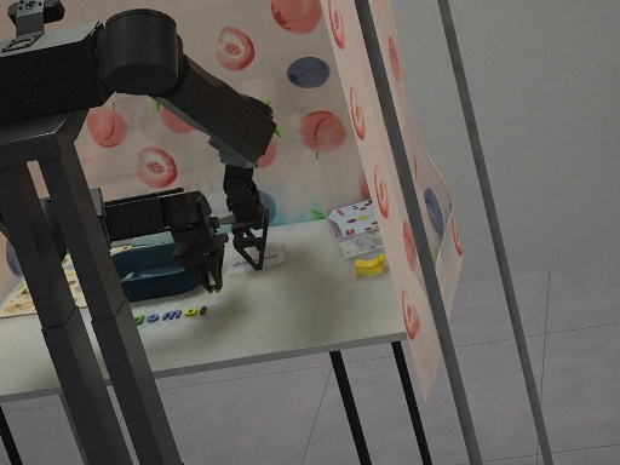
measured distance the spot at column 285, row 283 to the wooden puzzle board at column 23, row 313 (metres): 0.59
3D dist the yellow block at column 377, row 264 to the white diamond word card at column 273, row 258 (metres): 0.29
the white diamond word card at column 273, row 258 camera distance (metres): 3.29
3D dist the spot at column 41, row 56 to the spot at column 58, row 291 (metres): 0.41
